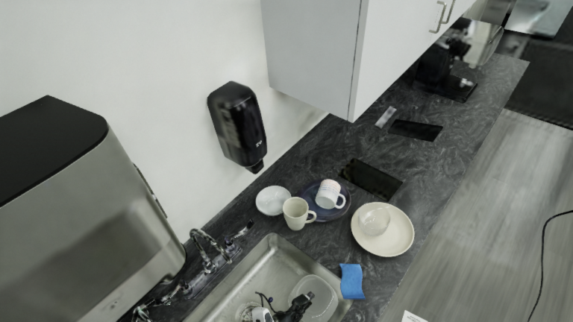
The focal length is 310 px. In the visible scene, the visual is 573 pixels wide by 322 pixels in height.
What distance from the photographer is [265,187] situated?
4.306 feet

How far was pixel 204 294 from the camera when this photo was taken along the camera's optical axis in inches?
41.36

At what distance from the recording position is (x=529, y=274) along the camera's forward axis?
187.2 centimetres

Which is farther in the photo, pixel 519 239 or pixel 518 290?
pixel 519 239

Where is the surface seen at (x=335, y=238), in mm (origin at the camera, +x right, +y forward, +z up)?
(182, 1166, -290)

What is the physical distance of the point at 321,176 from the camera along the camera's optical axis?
1379mm

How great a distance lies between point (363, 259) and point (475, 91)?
1.25 meters

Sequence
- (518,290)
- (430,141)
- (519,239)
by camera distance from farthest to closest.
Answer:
(519,239) > (518,290) > (430,141)

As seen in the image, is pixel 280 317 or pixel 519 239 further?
pixel 519 239

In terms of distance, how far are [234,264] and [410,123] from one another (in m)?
1.09

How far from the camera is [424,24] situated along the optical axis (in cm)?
103.5

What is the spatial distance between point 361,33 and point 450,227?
6.008ft

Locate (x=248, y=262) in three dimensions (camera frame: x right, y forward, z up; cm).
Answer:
(-14.5, 118.5, -38.5)

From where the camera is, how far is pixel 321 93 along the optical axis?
3.021 feet

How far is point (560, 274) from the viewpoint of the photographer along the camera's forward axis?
6.110 feet

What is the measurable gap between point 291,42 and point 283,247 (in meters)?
0.77

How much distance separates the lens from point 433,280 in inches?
73.89
